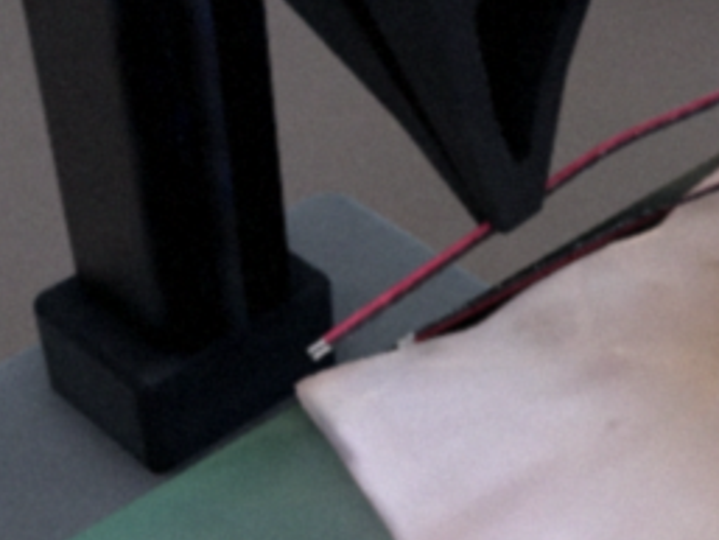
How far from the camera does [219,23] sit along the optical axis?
3.255 feet

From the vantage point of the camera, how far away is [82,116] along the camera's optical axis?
1.02 metres

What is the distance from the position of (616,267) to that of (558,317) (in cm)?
2.5

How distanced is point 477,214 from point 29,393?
86.6 cm

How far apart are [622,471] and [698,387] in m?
0.03

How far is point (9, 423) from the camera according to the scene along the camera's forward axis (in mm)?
1171

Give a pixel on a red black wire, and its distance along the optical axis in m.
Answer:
(370, 309), 0.349 m

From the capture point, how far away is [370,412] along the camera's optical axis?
380 millimetres

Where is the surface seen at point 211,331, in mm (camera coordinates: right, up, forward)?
(-94, -40, 1104)

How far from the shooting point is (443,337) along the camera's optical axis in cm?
39.8

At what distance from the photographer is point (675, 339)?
393 millimetres

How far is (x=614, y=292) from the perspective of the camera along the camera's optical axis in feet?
1.34

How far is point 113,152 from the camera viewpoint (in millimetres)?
1012

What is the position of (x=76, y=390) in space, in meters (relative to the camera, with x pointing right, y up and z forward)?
(-0.186, -0.080, 1.153)
